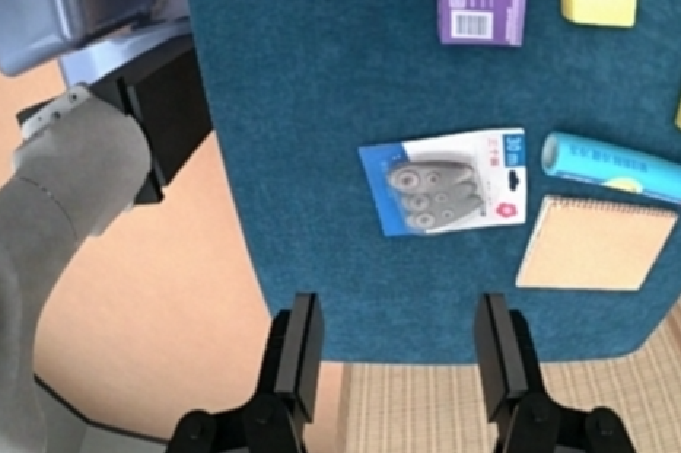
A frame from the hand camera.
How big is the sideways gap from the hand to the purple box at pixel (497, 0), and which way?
0.08 meters right

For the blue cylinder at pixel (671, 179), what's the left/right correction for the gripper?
0.31 meters right

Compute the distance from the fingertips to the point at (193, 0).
0.36 meters

